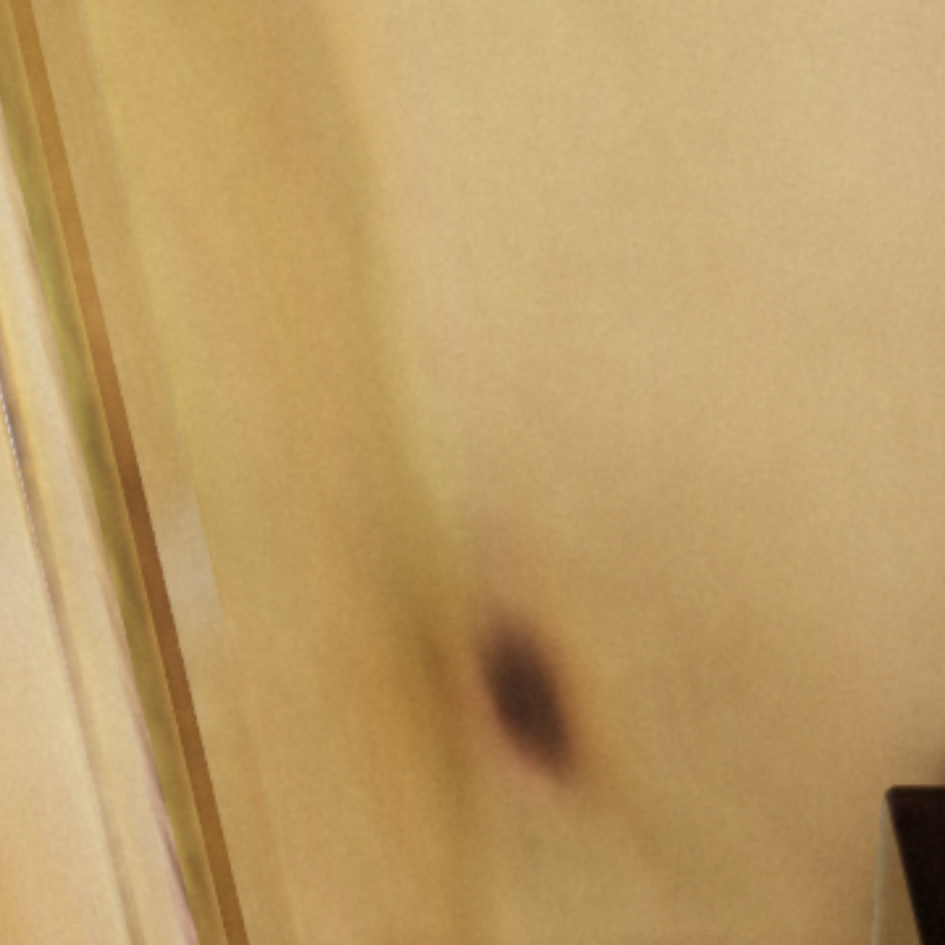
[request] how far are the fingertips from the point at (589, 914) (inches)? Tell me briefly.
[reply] Around 1.3 in, I'd say.
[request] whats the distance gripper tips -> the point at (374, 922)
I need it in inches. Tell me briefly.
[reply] I estimate 2.3 in.
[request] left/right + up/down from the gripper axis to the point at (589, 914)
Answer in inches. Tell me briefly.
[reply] Shift 0.5 in right and 0.8 in down.
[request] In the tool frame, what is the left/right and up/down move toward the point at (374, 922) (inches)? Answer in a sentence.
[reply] It's 0.2 in left and 1.4 in down in the gripper's frame.
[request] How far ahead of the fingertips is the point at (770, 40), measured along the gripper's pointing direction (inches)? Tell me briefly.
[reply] Estimated 0.5 in.
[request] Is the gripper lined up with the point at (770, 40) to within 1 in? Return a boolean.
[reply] False
